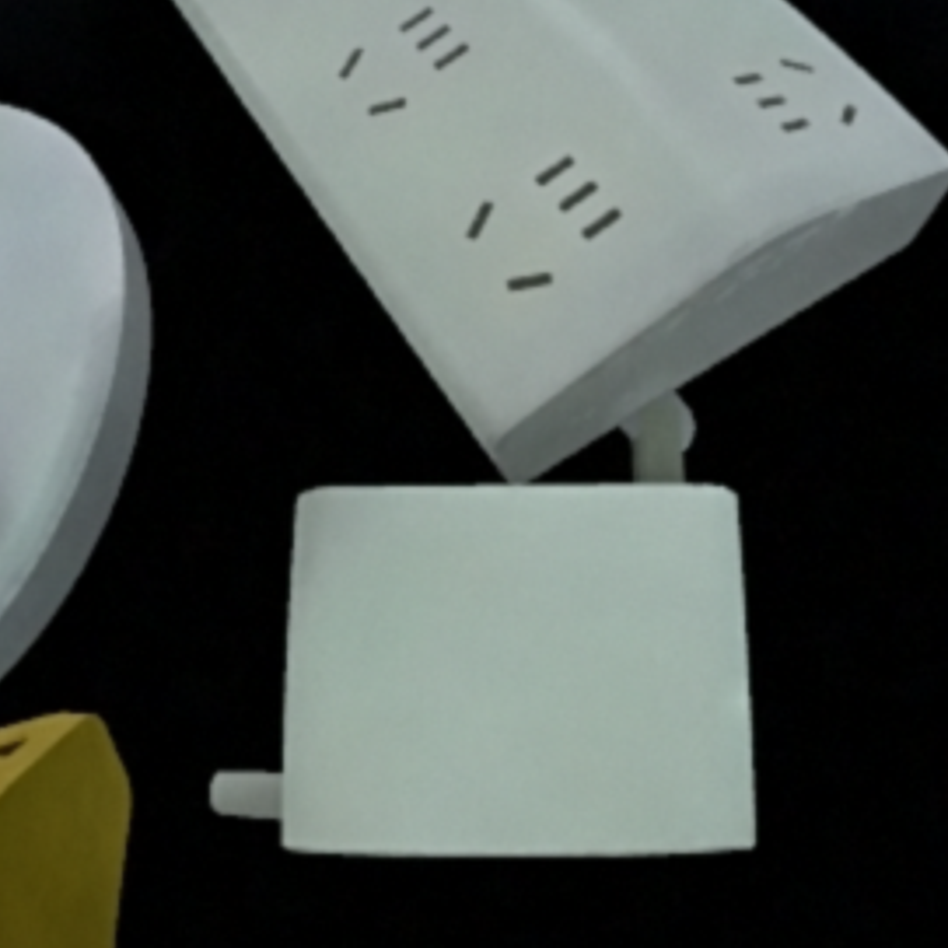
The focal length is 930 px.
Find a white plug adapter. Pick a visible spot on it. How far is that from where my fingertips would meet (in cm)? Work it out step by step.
Where the fingertips would meet: pixel (541, 744), depth ≈ 9.6 cm
White plug adapter: pixel (634, 711), depth ≈ 12.0 cm
Ahead = object depth - fingertip depth = 12.0 - 9.6 = 2.4 cm
Right of the fingertips ≈ 1.1 cm
Down from the fingertips ≈ 0.2 cm
Straight-line distance = √(ahead² + right² + down²) = √(2.4² + 1.1² + 0.2²) = 2.6 cm
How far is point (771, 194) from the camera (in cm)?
13.5
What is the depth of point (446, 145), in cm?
14.4
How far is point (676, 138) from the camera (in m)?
0.138
